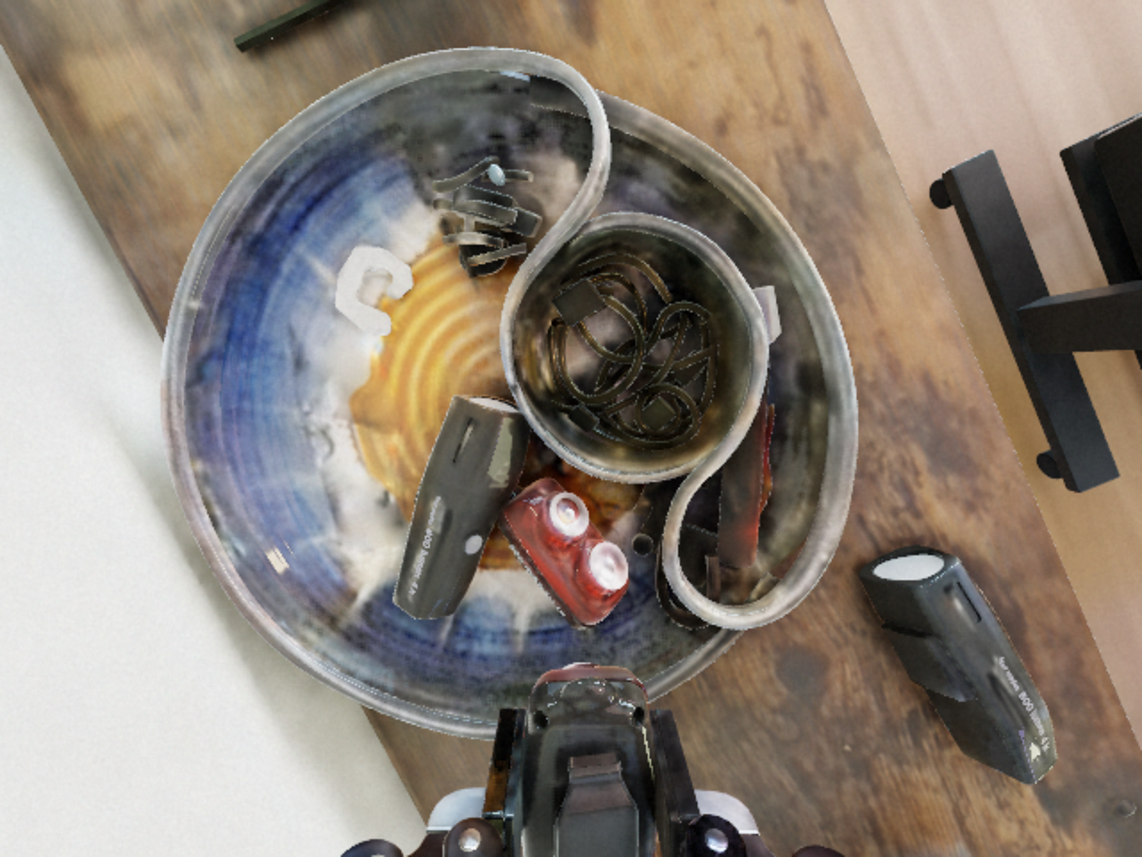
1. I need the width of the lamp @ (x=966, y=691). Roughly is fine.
4 cm.
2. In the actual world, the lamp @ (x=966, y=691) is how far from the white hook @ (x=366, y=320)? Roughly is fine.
31 cm.
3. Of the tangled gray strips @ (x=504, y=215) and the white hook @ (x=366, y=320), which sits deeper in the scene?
The white hook.
